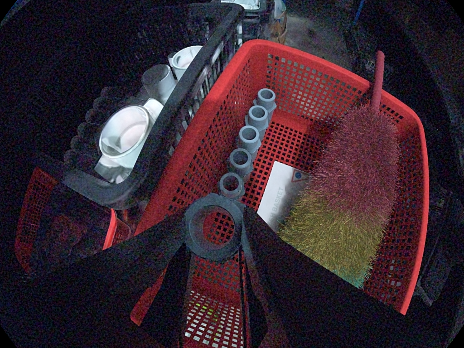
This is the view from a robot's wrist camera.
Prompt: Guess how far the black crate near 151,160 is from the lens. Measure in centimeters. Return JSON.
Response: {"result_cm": 12.6}

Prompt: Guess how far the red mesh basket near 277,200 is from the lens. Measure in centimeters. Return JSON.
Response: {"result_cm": 26.0}

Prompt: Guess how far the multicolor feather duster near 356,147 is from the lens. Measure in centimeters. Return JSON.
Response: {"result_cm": 16.0}

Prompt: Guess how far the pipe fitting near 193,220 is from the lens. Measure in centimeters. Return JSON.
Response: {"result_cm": 7.4}

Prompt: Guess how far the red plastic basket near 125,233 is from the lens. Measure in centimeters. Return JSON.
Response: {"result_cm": 32.0}

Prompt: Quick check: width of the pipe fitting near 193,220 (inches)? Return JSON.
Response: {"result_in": 0.9}

